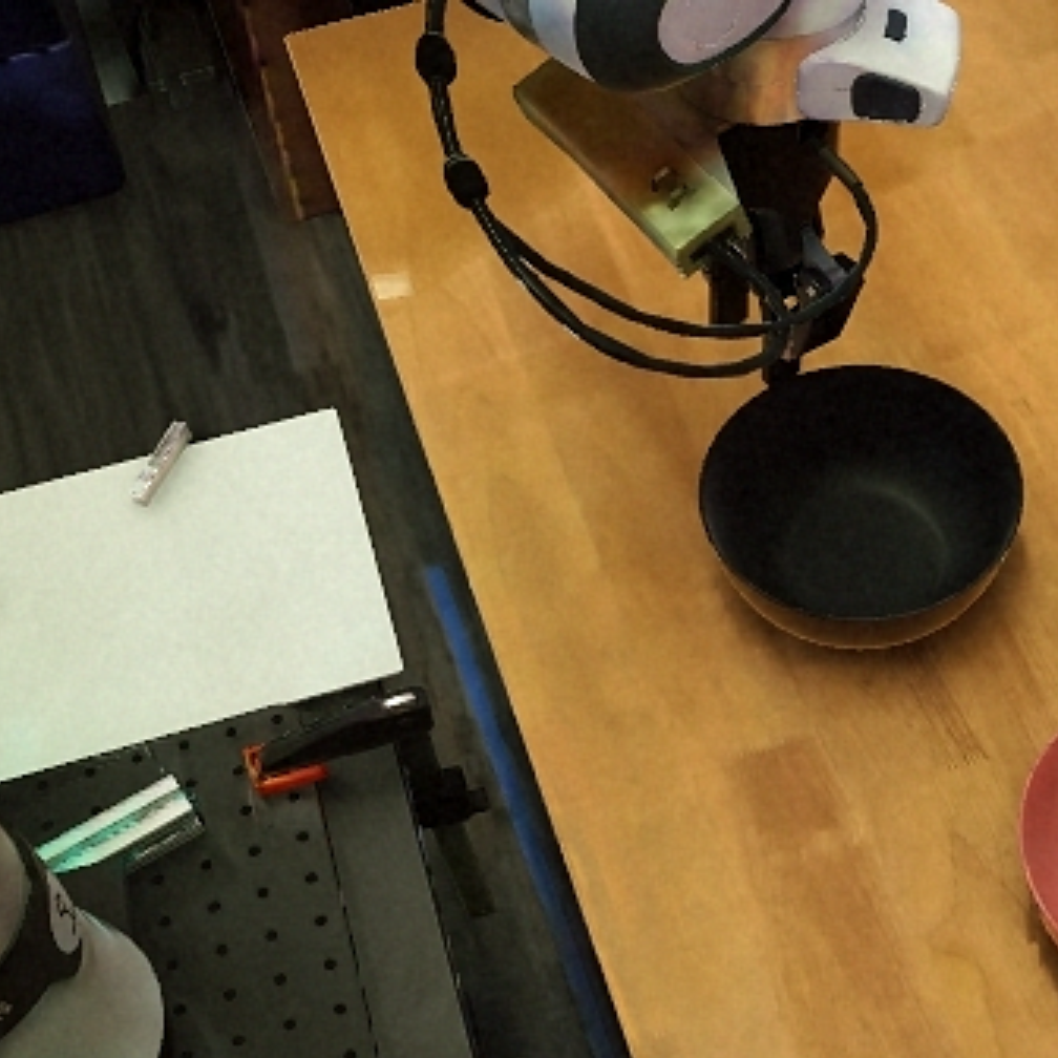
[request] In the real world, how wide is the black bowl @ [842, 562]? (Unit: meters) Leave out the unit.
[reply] 0.17
